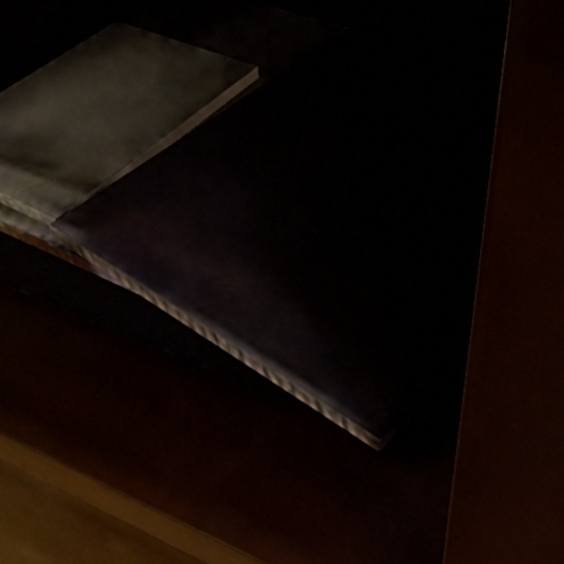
**Question:** Find the depth of the magazine near [336, 180]. Roughly is fine. Reply in plain English.
**Answer:** 16 inches from the camera.

**Question:** Compare the spot at pixel [147, 84] with the spot at pixel [2, 474]: which one is closer to the camera? Reply in plain English.
**Answer:** That's the spot at pixel [147, 84].

**Question:** How far does the camera sit from the booklet near [51, 129]? Roughly is fine. Reply in plain English.
**Answer:** About 18 inches.

**Question:** What distance is the spot at pixel [441, 496] from the camera at? Roughly is fine. Reply in plain English.
**Answer:** I'd say 14 inches.

